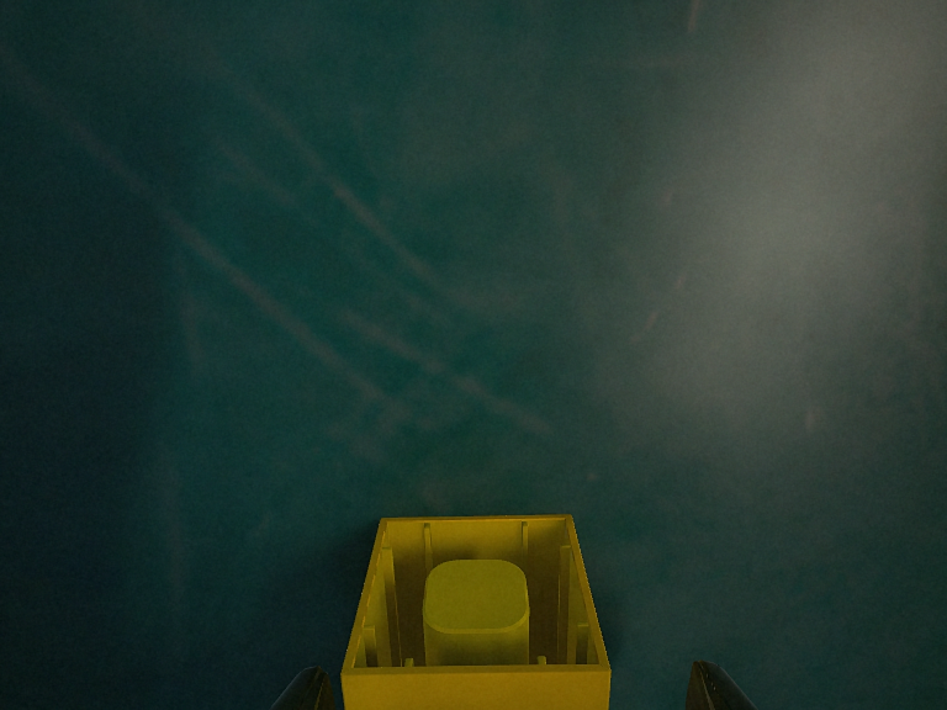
**Question:** remaining TCP advance to pixel (832,432) (cm)? Answer in a sentence.
**Answer:** Along where the gripper points, the separation between its tips and pixel (832,432) is 2.1 cm.

**Question:** I want to know the distance between the gripper fingertips and pixel (534,391). In cm, please. Answer in a sentence.
**Answer:** From the end effector fingertips to pixel (534,391) it is 4.7 cm.

**Question:** Quick one: is pixel (832,432) leftward of the tool tip? Write 1 for yes and 0 for no.
**Answer:** 0

**Question:** How far am I from pixel (795,307), measured at the fingertips (cm)? Answer in a sentence.
**Answer:** Pixel (795,307) is located 7.3 cm from the end effector's fingertips.

